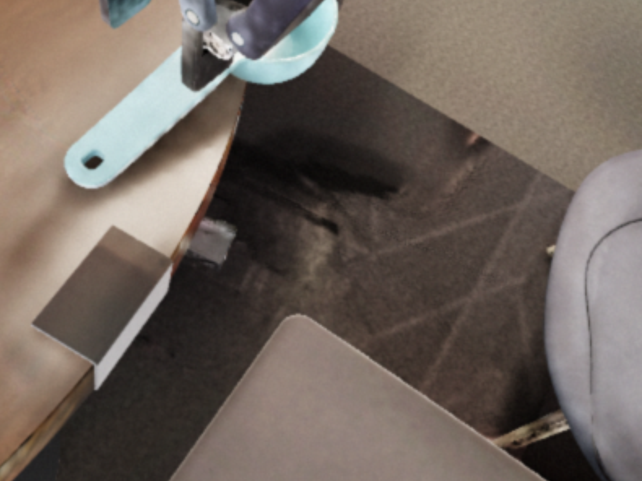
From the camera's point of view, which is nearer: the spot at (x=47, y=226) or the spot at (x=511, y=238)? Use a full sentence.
Between the spot at (x=47, y=226) and the spot at (x=511, y=238), the one more in the foreground is the spot at (x=47, y=226).
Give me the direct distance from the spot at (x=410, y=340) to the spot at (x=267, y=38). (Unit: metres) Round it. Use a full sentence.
The distance of the spot at (x=410, y=340) from the spot at (x=267, y=38) is about 1.4 m.
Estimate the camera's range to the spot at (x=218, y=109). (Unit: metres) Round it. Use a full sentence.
Relative to the camera, the spot at (x=218, y=109) sits at a depth of 0.3 m.
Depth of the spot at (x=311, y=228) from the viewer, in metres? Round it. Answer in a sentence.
The distance between the camera and the spot at (x=311, y=228) comes out to 1.6 m.
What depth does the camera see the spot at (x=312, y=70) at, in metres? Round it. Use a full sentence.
In camera coordinates, the spot at (x=312, y=70) has a depth of 1.8 m.
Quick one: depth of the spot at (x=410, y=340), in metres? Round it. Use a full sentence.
From the lens, the spot at (x=410, y=340) is about 1.5 m away.
